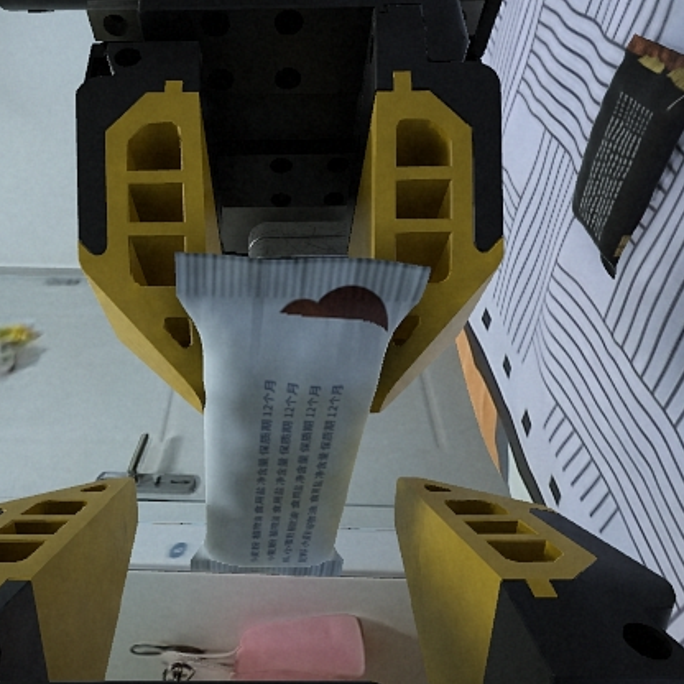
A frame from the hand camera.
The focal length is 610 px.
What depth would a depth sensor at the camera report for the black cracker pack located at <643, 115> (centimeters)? 28.5 cm
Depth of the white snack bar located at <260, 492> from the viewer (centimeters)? 13.2 cm
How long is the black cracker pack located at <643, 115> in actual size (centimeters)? 9.7 cm
